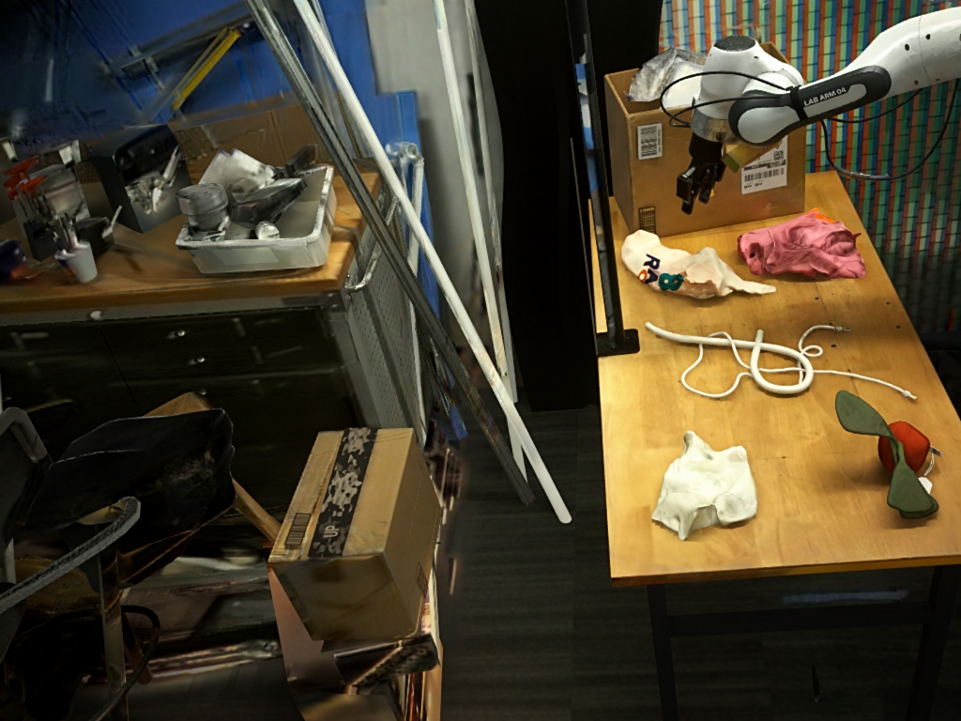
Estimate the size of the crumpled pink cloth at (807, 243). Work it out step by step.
Physical size ~ 23.6 cm
Edges: (737, 243), (855, 243)
Apparent size = 855 - 737 = 118 px
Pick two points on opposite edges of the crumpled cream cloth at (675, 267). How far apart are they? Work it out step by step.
Physical size ~ 34.6 cm
Edges: (620, 253), (772, 292)
Apparent size = sqrt((772 - 620)**2 + (292 - 253)**2) = 157 px
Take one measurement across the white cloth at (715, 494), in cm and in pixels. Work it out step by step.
Physical size ~ 15.5 cm
Edges: (662, 478), (757, 507)
Apparent size = sqrt((757 - 662)**2 + (507 - 478)**2) = 99 px
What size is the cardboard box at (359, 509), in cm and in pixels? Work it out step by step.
Physical size ~ 41.8 cm
Edges: (335, 640), (375, 427)
Apparent size = sqrt((375 - 335)**2 + (640 - 427)**2) = 217 px
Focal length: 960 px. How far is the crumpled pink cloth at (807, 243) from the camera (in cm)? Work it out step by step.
Distance = focal length * physical size / apparent size = 960 * 23.6 / 118 = 192.0 cm
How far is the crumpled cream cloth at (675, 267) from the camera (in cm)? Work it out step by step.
Distance = focal length * physical size / apparent size = 960 * 34.6 / 157 = 211.6 cm
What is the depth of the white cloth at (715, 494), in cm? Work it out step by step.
Distance = focal length * physical size / apparent size = 960 * 15.5 / 99 = 150.3 cm
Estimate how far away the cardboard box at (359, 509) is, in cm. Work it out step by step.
Distance = focal length * physical size / apparent size = 960 * 41.8 / 217 = 184.9 cm
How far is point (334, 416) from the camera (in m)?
2.441
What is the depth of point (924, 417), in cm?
161.7
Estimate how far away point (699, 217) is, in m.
2.184
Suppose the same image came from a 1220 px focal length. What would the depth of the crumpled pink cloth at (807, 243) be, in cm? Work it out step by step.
Distance = focal length * physical size / apparent size = 1220 * 23.6 / 118 = 244.0 cm
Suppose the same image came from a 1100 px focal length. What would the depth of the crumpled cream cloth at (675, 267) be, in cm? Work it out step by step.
Distance = focal length * physical size / apparent size = 1100 * 34.6 / 157 = 242.4 cm
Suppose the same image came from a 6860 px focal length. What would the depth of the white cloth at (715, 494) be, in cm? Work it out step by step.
Distance = focal length * physical size / apparent size = 6860 * 15.5 / 99 = 1074.0 cm
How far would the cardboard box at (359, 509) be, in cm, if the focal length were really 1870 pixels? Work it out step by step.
Distance = focal length * physical size / apparent size = 1870 * 41.8 / 217 = 360.2 cm
